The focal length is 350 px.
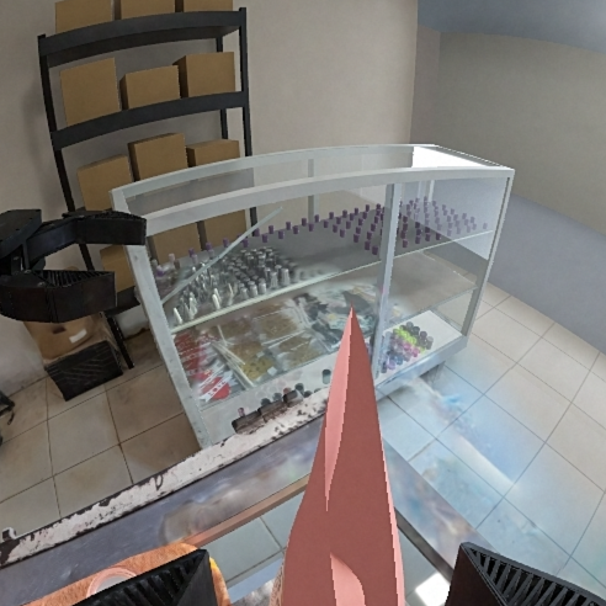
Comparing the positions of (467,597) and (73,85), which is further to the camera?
(73,85)

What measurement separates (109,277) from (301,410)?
20.0 cm

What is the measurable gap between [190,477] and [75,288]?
173mm

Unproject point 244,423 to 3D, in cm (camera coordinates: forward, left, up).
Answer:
(28.8, 5.3, -10.5)

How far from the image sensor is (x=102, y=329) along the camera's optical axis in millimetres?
1635

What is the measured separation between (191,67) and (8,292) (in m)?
1.596

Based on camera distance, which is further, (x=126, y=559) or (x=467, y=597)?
(x=126, y=559)

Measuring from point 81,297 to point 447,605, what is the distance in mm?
242

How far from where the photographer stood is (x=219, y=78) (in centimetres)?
139.3

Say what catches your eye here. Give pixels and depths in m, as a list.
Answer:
- black crate [91,368]: 1.643 m

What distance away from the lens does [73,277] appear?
0.193 metres

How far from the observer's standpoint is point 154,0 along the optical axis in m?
1.016

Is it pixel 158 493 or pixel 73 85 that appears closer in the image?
pixel 158 493

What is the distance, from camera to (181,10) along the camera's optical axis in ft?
3.705

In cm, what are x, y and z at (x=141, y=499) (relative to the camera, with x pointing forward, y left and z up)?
(22.9, 13.6, -15.5)

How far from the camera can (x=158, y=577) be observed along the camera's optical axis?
0.060m

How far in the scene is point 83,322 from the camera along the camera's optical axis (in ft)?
5.018

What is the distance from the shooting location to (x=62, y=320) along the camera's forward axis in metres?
0.188
